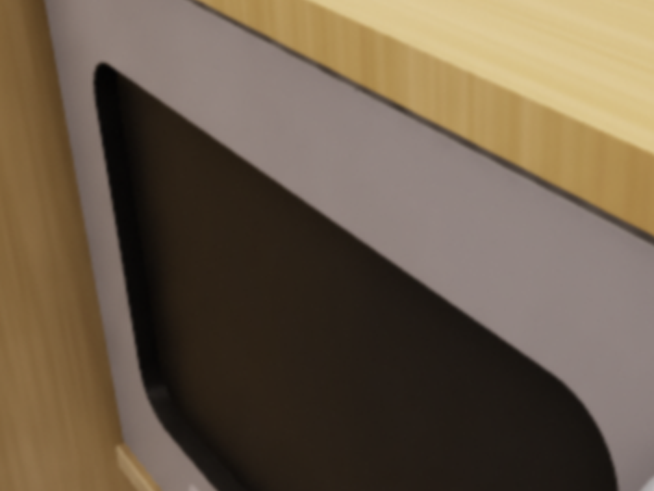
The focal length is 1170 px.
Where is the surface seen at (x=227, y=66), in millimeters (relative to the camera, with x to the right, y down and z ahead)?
(-22, -39, 259)

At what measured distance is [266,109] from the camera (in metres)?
0.248

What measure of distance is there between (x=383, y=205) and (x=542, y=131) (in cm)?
5.5

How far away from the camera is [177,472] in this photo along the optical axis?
1.282 ft

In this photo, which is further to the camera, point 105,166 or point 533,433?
point 105,166

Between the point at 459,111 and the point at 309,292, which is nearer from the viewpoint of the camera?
the point at 459,111

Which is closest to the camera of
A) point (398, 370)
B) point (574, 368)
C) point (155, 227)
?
point (574, 368)

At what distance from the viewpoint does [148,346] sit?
39.1 centimetres

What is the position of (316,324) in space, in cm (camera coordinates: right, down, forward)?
(-0.3, 1.9, 27.6)

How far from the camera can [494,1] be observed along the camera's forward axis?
0.209m

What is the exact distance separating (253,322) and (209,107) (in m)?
0.064

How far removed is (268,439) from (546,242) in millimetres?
168

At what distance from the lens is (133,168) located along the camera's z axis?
0.359m

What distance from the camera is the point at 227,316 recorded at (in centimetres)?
32.6

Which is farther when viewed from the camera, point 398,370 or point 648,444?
point 398,370

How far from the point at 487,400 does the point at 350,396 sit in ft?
0.193

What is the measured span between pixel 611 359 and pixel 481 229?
0.108 ft

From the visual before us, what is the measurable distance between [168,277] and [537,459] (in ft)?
0.582

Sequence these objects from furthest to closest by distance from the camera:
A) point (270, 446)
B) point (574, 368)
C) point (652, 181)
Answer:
point (270, 446) > point (574, 368) > point (652, 181)

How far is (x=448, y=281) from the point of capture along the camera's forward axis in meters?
0.204

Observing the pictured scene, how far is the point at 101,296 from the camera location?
0.408 meters

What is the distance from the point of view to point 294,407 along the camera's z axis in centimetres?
30.3

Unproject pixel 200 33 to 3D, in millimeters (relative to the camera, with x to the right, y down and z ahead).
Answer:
(-28, -48, 267)
